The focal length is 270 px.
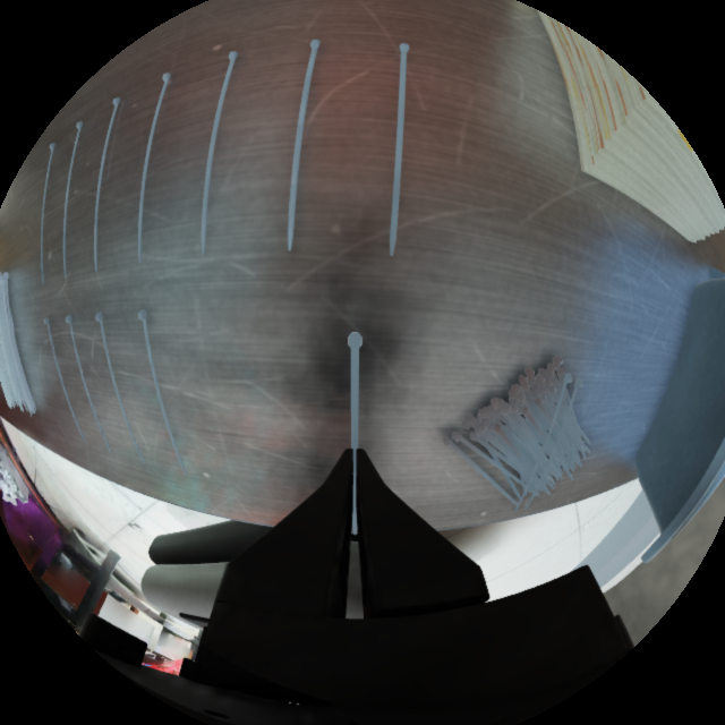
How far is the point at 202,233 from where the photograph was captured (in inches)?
3.83

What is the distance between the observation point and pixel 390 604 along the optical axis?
0.03 metres

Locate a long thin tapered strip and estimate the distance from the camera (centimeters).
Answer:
[291,206], 9.5 centimeters

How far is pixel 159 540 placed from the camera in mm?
322

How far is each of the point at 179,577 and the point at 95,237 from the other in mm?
412

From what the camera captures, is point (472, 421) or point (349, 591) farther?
point (349, 591)

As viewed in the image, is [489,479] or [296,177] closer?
[296,177]

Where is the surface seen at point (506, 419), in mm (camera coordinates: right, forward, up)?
(79, 133, -31)

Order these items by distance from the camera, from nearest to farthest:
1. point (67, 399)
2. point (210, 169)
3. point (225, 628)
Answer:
point (225, 628), point (210, 169), point (67, 399)

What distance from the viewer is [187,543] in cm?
28.8

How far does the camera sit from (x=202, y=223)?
3.76 inches

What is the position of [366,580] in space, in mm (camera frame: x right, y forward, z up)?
(1, 70, -73)

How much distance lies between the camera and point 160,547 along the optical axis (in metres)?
0.30

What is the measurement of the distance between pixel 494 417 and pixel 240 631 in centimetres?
13.9

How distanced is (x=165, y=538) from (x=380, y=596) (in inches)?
21.02

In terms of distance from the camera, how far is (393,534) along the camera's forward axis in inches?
1.91

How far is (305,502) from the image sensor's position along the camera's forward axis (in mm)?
61

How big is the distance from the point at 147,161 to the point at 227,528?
39.3 centimetres
